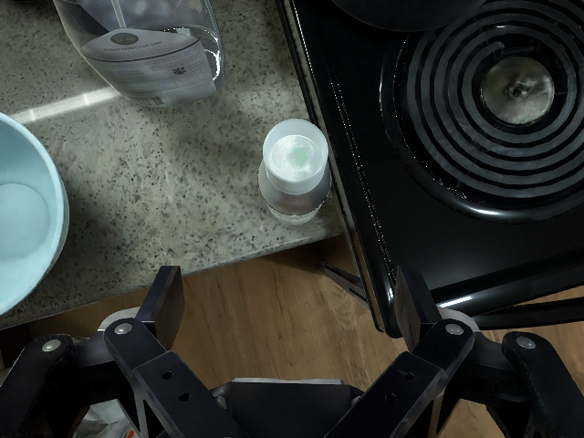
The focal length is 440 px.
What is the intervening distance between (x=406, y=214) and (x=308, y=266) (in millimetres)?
922

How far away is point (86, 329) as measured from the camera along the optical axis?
4.204ft

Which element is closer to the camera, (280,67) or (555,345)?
(280,67)

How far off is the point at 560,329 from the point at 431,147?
118.7 cm

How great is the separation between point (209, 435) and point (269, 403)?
0.77 inches

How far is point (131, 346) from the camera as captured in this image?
0.409 ft

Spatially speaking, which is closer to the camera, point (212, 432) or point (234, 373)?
point (212, 432)

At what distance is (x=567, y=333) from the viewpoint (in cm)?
127.7

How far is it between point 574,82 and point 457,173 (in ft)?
0.433

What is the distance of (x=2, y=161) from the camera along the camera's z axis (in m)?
0.420

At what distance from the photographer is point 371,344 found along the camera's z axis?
127.6 centimetres

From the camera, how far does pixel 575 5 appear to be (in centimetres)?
39.7

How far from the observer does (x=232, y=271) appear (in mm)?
1293

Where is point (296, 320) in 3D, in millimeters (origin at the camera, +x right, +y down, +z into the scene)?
(12, 298, 1282)

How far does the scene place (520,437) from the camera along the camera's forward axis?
0.123 metres

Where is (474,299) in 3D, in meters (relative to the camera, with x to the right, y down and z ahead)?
(0.153, 0.068, 0.367)
